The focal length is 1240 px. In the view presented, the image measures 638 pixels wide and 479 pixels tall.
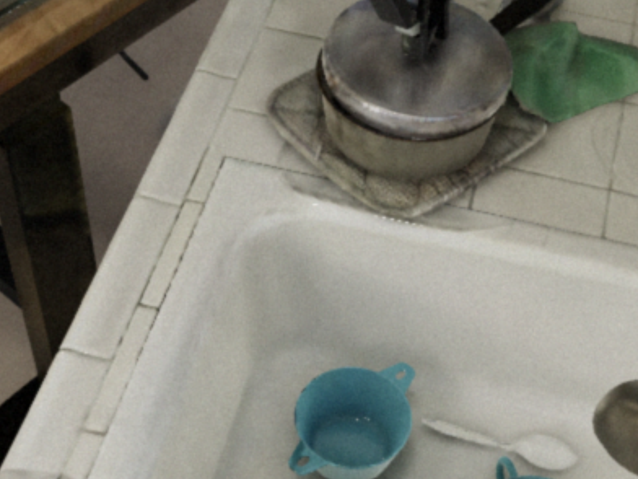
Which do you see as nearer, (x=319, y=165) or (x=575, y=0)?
(x=319, y=165)

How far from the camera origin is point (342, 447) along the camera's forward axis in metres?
1.09

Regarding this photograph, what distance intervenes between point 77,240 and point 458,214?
780 mm

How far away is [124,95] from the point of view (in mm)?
2404

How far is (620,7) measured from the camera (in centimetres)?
119.2

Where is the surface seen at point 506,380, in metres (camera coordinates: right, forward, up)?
(0.168, 1.106, -0.126)

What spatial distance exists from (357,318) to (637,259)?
0.25 metres

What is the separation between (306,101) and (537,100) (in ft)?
0.66

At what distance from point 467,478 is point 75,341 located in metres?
0.37

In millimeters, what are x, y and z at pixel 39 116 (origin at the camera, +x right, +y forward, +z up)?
(-326, 1475, 144)

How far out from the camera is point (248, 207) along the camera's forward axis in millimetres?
1006

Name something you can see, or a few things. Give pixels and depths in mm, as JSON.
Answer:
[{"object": "silver pot lid", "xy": [448, 90], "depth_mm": 976}]

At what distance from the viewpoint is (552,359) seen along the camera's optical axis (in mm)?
1070

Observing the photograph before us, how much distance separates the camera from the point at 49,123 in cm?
148.4

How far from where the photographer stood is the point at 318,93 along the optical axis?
1.08 meters

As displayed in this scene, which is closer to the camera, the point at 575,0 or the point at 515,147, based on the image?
the point at 515,147

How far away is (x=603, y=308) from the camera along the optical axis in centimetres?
100.9

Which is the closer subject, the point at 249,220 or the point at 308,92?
the point at 249,220
